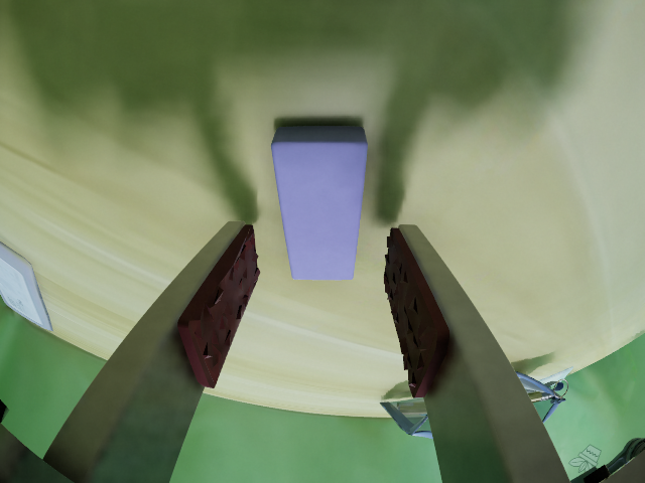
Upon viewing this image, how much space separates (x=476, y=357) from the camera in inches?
1.19

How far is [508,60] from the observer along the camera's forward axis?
0.150ft

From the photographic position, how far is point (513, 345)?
7.37 inches

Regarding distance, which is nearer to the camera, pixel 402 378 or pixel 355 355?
pixel 355 355

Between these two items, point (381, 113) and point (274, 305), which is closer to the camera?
point (381, 113)

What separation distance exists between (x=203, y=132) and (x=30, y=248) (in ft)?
0.51

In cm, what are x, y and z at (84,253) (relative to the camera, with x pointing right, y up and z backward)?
(-11.9, -0.6, -10.5)

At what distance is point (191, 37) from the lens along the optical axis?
1.79 inches

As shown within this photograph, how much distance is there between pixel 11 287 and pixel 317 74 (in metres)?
0.32

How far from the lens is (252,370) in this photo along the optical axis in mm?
226

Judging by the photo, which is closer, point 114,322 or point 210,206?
point 210,206

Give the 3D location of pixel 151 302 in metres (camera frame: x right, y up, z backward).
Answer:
(-0.097, -0.035, -0.137)

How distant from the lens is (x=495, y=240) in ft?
0.30

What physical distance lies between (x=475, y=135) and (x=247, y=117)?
0.189 ft

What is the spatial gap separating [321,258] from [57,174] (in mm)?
104

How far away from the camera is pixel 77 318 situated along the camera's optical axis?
0.599 feet

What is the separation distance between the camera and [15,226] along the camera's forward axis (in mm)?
91
